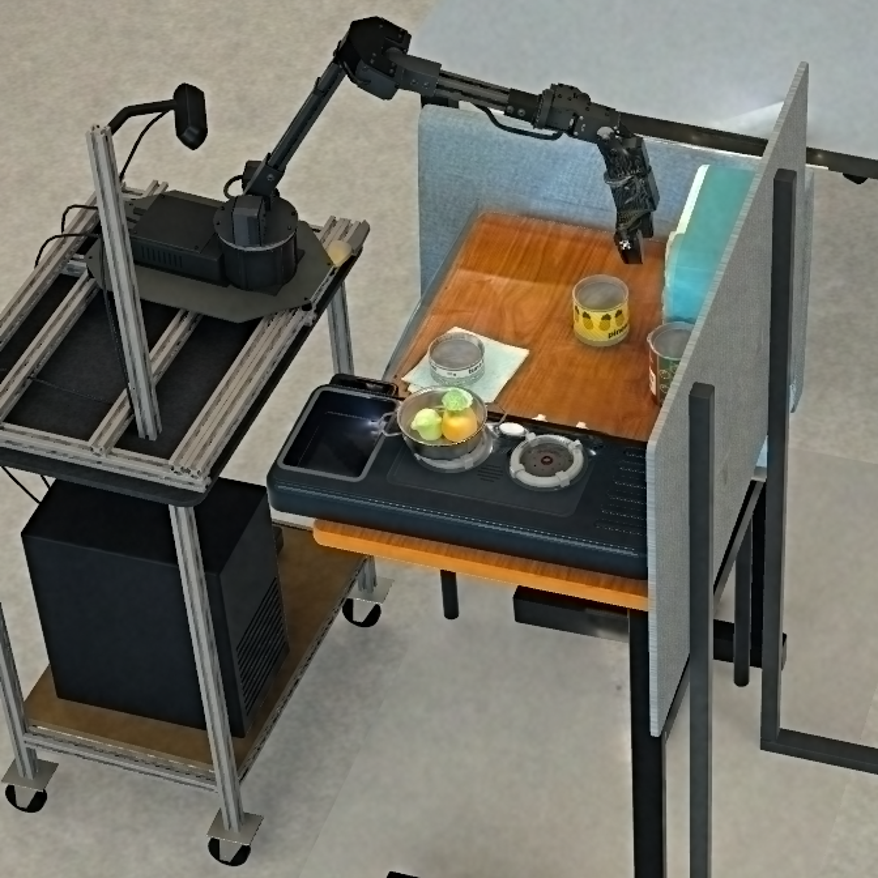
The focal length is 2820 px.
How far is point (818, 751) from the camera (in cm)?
373.7
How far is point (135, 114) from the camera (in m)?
2.986
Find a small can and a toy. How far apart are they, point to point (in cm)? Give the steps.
Small can: at (468, 362), depth ≈ 327.0 cm
Toy: at (452, 427), depth ≈ 311.5 cm
Offset in the image plane ≈ 7.3 cm
Depth offset = 327.0 - 311.5 = 15.5 cm
Straight-line distance = √(offset in the image plane² + depth offset²) = √(7.3² + 15.5²) = 17.1 cm
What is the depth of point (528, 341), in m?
3.338
